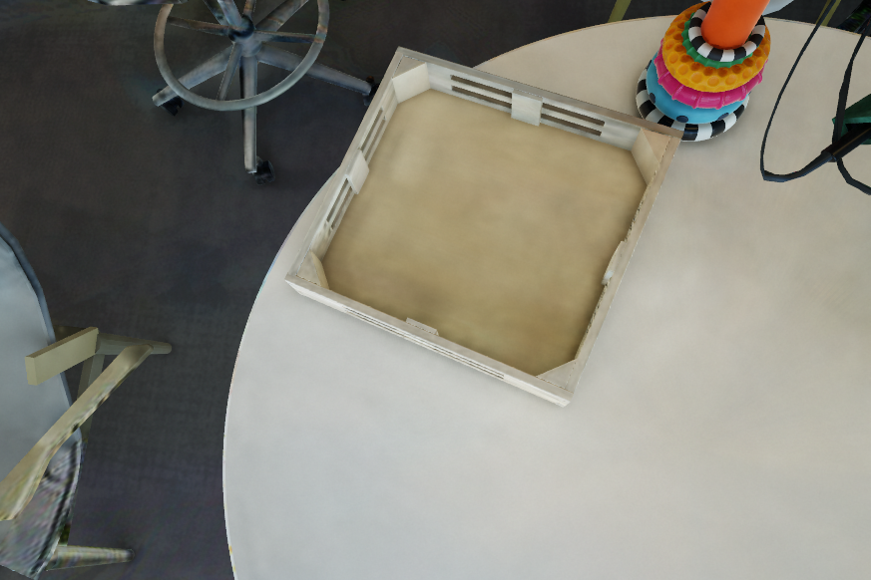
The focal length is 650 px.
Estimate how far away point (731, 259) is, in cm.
63.1
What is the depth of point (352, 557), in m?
0.639
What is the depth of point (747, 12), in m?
0.517
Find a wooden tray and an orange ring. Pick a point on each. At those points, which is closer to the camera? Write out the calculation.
Wooden tray: pixel (504, 190), depth ≈ 68.6 cm
Orange ring: pixel (700, 76), depth ≈ 57.6 cm
Comparison: 57.6 < 68.6
Answer: orange ring
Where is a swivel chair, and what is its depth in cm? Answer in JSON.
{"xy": [242, 29], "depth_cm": 175.8}
